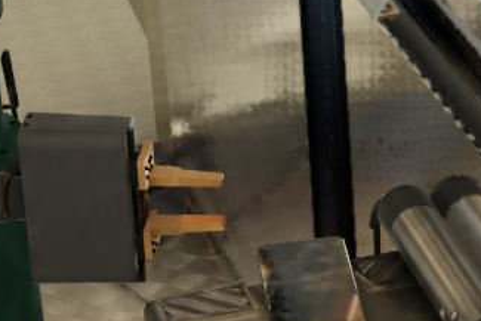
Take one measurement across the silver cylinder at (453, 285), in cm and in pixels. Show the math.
Real size ~ 4.4 cm
Edges: (432, 301), (477, 269)
Size in pixels = sqrt((477 - 432)**2 + (301 - 269)**2) = 55 px
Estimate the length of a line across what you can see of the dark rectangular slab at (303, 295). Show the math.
Real size ~ 7.7 cm
Edges: (265, 303), (356, 285)
Size in pixels = sqrt((356 - 265)**2 + (303 - 285)**2) = 93 px
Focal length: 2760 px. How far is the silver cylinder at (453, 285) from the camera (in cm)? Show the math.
Depth = focal length * real size / size in pixels = 2760 * 4.4 / 55 = 220.8 cm
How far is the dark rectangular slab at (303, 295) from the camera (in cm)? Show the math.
Depth = focal length * real size / size in pixels = 2760 * 7.7 / 93 = 228.5 cm
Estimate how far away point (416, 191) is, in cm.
230.5
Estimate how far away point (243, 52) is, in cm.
297.0
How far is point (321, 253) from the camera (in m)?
2.288
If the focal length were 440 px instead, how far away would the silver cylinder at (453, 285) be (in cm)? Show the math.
Depth = focal length * real size / size in pixels = 440 * 4.4 / 55 = 35.2 cm
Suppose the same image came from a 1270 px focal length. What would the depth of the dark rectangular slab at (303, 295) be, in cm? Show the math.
Depth = focal length * real size / size in pixels = 1270 * 7.7 / 93 = 105.2 cm
